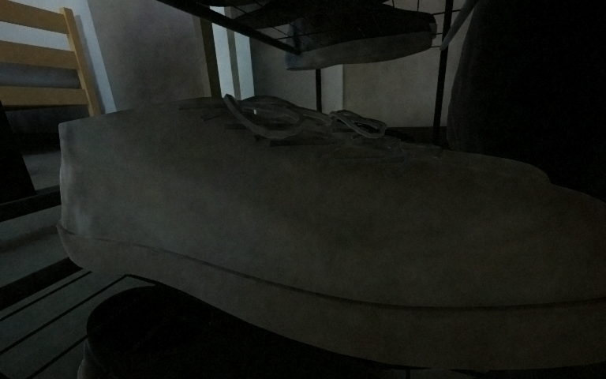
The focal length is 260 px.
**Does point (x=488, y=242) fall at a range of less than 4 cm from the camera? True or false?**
False

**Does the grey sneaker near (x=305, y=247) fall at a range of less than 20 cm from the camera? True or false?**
True

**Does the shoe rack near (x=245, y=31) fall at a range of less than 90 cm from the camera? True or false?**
True

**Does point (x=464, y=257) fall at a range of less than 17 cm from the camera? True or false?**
True

